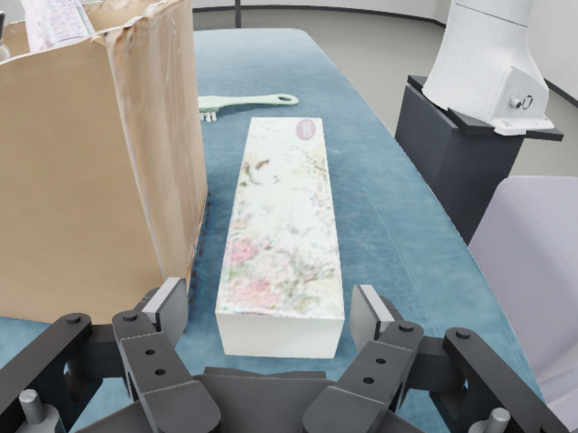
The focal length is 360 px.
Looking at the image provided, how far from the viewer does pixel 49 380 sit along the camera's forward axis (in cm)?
7.1

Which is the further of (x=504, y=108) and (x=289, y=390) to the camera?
(x=504, y=108)

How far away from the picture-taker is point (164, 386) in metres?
0.07

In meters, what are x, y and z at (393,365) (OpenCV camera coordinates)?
(0.025, 0.035, 0.077)

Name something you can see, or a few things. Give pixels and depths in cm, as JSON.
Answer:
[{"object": "floral carton", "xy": [280, 158], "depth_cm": 24.5}, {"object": "green comb", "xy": [218, 103], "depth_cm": 37.6}]

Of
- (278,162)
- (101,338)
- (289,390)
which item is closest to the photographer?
(289,390)

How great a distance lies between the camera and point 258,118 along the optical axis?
0.952 ft

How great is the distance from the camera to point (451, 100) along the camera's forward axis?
419 mm

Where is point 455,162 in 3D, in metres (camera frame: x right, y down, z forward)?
(0.225, -0.075, 0.445)

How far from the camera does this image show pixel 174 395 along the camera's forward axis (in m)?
0.06

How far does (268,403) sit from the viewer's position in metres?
0.07

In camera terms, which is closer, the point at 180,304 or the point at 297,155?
the point at 180,304

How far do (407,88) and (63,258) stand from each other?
0.51 metres

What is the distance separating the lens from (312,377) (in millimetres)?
83

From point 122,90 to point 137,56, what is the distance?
1.3cm

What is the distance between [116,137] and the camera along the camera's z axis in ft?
0.34

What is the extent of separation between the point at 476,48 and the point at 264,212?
0.36 m

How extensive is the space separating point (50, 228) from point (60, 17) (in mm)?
109
